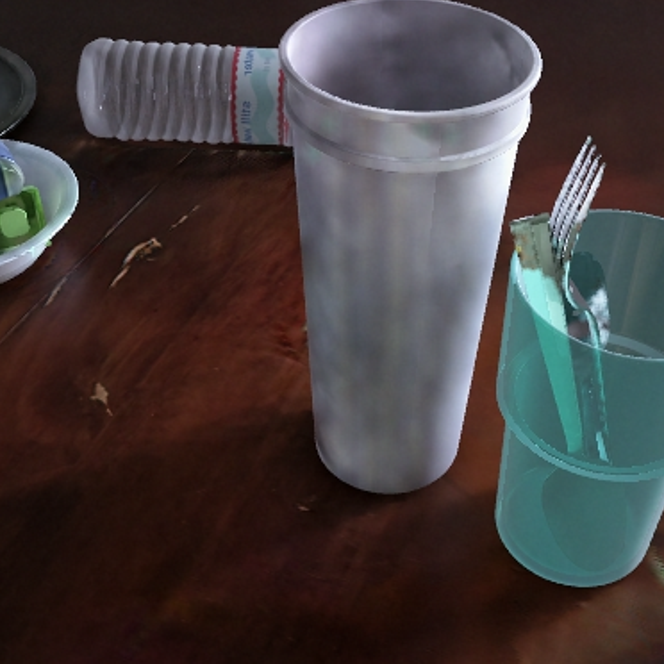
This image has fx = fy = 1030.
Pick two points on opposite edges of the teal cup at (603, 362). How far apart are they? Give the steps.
Actual size ≈ 15.3 cm
Edge pixels: (524, 565), (661, 217)
Size in the image = √((661 - 524)² + (565 - 217)²) = 374 px
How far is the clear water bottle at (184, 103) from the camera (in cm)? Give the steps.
Actual size ≈ 6.1 cm
Edge pixels: (183, 140), (187, 44)
Size in the image = √((187 - 183)² + (140 - 44)²) = 96 px
Depth = focal length · actual size / size in the image = 1030 · 6.1 / 96 = 65.4 cm
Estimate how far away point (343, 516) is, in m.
0.455
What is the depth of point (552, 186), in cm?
66.3
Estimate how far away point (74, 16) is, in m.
0.828
